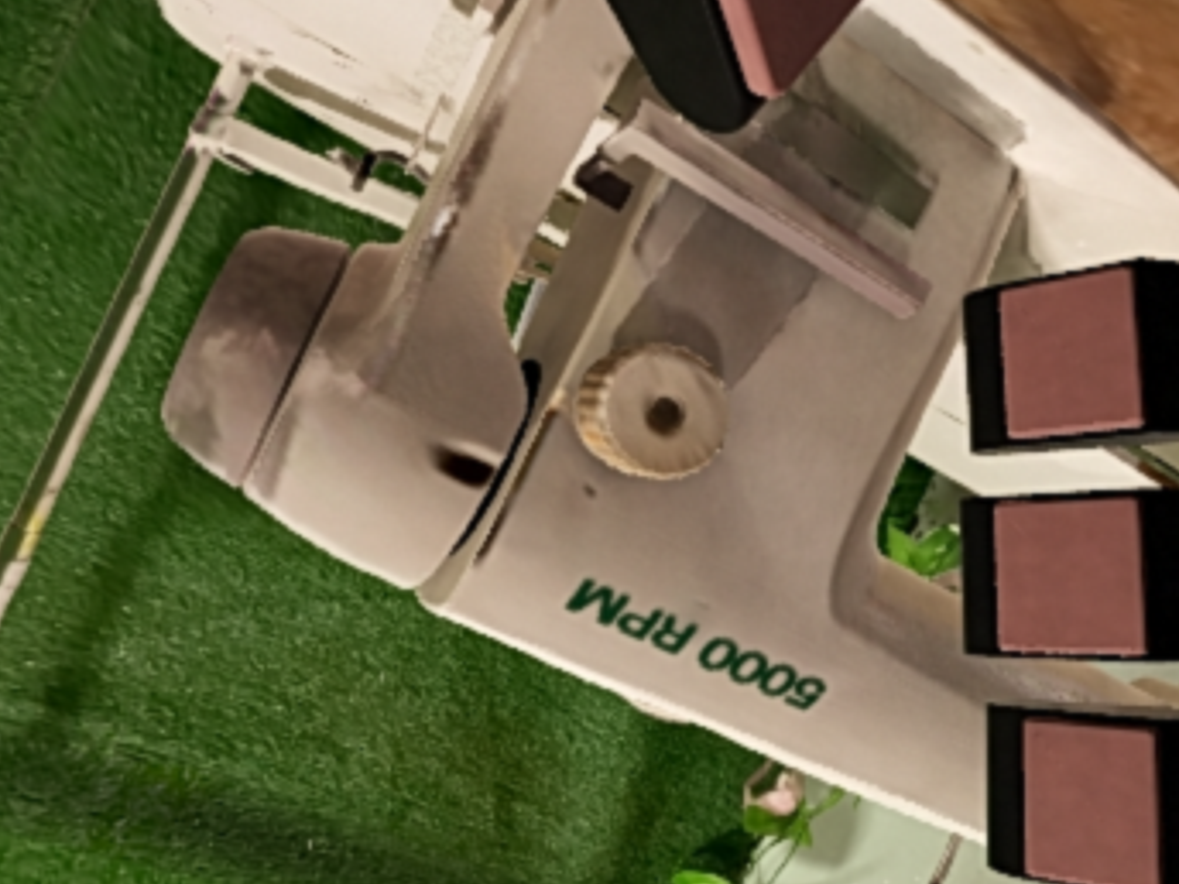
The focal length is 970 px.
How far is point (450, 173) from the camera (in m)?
0.261
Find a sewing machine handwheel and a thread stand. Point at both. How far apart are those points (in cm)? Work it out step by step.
Sewing machine handwheel: at (265, 268), depth ≈ 27.2 cm
Thread stand: at (8, 560), depth ≈ 53.9 cm
Difference across the image ≈ 25.1 cm
Depth difference = 53.9 − 27.2 = 26.7 cm
Straight-line distance = √(difference across the image² + depth difference²) = √(25.1² + 26.7²) = 36.6 cm
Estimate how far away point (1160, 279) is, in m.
0.142
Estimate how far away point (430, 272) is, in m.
0.264
